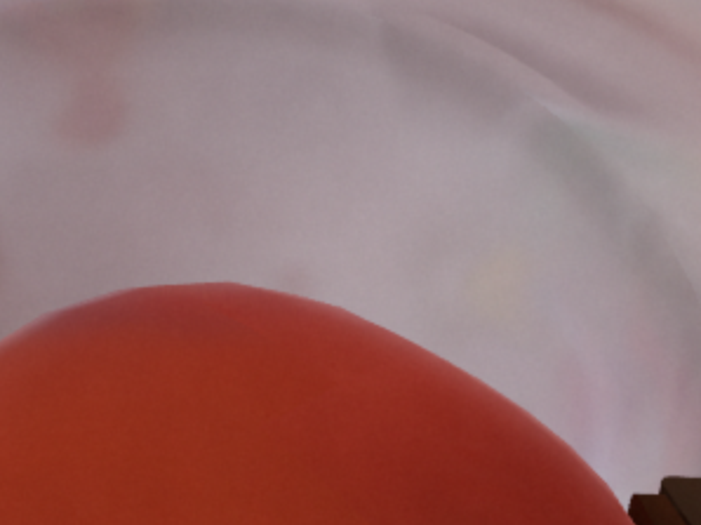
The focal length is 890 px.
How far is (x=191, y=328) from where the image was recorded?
52 mm

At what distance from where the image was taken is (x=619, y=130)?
10.1 centimetres

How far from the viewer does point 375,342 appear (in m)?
0.055

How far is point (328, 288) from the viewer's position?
0.409 feet

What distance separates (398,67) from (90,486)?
85mm

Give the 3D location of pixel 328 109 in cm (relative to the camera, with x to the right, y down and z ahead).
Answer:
(-0.3, -2.0, 11.8)

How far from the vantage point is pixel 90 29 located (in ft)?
0.372

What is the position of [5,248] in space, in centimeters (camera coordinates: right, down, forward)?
(-4.8, -0.2, 12.1)

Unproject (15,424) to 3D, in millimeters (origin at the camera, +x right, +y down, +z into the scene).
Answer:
(-18, 9, 46)

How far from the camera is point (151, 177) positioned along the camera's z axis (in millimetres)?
119

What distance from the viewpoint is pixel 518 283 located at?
4.95 inches

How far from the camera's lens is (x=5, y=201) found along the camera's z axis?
119mm

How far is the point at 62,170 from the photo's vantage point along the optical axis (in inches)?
4.67
